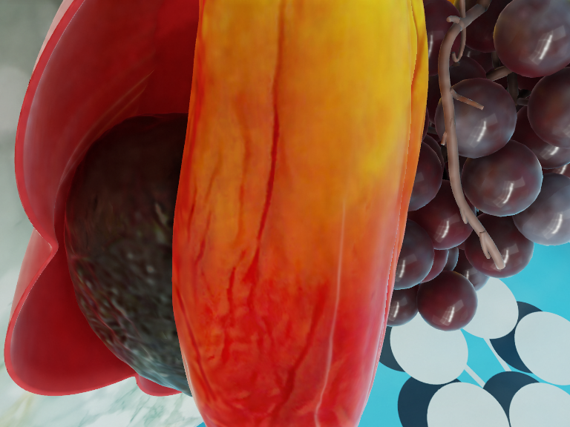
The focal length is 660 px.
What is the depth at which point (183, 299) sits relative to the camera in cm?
12.6

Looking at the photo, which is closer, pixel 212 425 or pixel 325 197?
pixel 325 197

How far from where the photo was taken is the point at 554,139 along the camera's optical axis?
0.473 feet

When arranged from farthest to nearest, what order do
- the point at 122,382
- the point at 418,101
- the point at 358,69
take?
1. the point at 122,382
2. the point at 418,101
3. the point at 358,69

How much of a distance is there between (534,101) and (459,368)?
53.3 centimetres

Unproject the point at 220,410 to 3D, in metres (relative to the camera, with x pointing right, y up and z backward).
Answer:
(-0.012, -0.038, -0.128)

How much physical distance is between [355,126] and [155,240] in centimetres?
6.6

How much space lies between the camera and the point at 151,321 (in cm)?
16.1

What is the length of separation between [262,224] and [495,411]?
57.1 centimetres

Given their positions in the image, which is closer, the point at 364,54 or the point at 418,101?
the point at 364,54

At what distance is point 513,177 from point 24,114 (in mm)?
101

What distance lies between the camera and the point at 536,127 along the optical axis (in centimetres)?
14.6

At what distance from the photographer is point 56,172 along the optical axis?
0.458 ft

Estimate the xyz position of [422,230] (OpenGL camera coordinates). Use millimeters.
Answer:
(34, -4, -164)

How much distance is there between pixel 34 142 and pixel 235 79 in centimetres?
3.9

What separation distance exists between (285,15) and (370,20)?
14 mm

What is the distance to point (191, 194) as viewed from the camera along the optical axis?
12.2 centimetres

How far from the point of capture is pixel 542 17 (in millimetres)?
132

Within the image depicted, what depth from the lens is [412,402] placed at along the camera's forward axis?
1.996 feet

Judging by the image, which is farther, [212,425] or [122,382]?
[122,382]

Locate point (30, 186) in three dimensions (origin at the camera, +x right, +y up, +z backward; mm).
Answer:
(-45, 5, -117)

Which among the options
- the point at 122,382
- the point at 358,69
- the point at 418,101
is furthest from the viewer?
the point at 122,382

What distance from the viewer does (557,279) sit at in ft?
2.337
